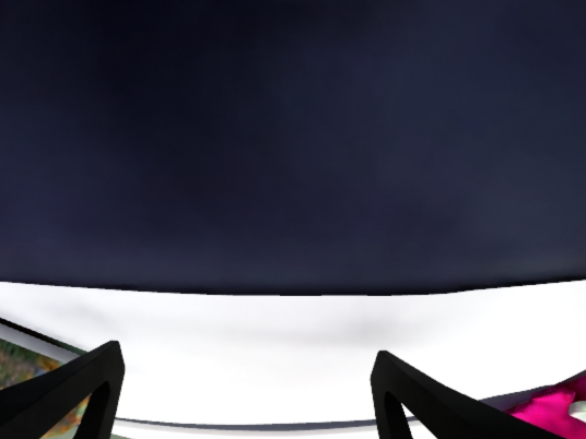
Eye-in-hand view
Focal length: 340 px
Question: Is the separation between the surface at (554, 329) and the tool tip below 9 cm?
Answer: no

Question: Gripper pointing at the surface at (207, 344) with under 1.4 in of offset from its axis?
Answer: yes

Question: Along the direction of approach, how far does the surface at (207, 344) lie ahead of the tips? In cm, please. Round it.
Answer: 1 cm

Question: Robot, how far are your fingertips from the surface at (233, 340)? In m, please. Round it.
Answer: 0.01 m

